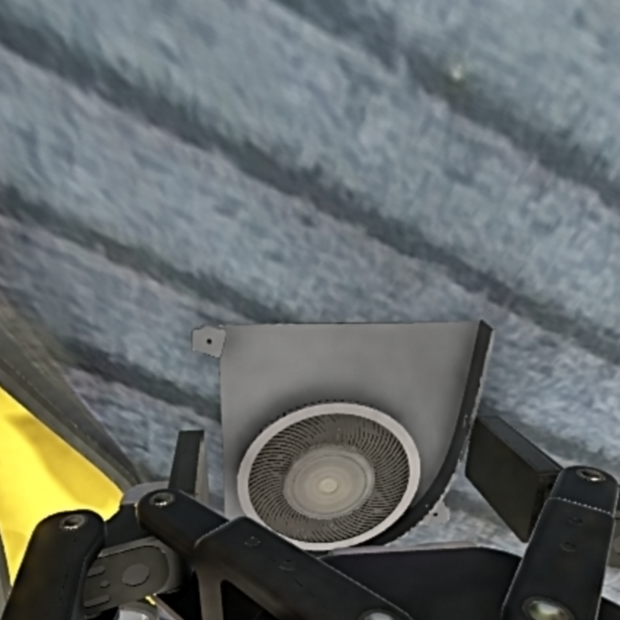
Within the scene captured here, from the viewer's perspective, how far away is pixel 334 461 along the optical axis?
0.158 metres

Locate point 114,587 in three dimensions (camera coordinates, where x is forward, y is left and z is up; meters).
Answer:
(0.093, 0.044, -0.062)

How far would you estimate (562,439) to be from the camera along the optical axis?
181 millimetres

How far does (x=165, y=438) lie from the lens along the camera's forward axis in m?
0.156

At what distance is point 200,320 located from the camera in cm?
14.7

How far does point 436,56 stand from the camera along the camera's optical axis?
0.139 meters

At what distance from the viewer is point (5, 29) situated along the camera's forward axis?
0.399ft

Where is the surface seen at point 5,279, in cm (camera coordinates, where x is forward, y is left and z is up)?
(13.5, 8.7, 0.5)

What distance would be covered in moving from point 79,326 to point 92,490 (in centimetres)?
5.6

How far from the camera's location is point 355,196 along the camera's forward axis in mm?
145

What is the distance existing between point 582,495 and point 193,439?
0.099 metres

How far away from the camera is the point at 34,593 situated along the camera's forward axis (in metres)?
0.073
